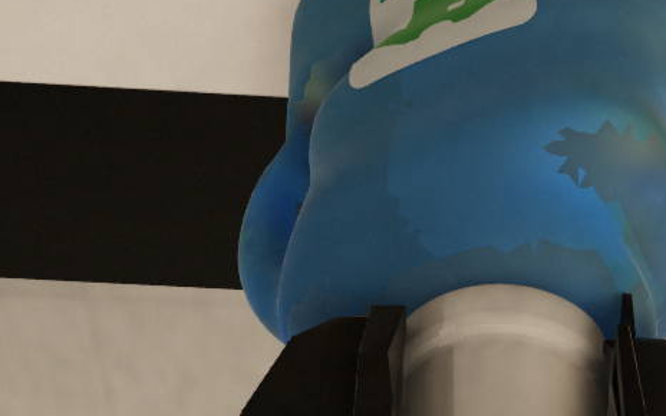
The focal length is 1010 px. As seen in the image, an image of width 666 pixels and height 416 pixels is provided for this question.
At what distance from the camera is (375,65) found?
0.14 m

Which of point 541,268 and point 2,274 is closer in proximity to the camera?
point 541,268

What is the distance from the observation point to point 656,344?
0.10 meters

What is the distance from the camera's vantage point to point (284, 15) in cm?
22.5

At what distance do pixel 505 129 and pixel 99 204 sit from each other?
2.731ft

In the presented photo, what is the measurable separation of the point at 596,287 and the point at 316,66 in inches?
2.90

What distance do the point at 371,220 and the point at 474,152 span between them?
0.046ft

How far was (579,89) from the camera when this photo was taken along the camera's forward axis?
0.11m

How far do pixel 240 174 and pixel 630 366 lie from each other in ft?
2.59

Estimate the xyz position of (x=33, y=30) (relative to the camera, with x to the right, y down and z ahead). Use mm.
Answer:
(-65, -39, 235)

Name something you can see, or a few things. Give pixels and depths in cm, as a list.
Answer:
- blue detergent bottle (504, 145): 11.0 cm

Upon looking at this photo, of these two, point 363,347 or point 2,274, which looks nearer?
point 363,347

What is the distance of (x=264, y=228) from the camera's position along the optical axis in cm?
15.4

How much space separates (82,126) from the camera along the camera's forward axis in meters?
0.87

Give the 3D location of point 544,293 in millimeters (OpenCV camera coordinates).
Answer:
(22, 9, 104)

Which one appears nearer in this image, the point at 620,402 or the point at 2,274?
the point at 620,402

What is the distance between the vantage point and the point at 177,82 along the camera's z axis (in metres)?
0.24

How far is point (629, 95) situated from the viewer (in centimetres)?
11.4
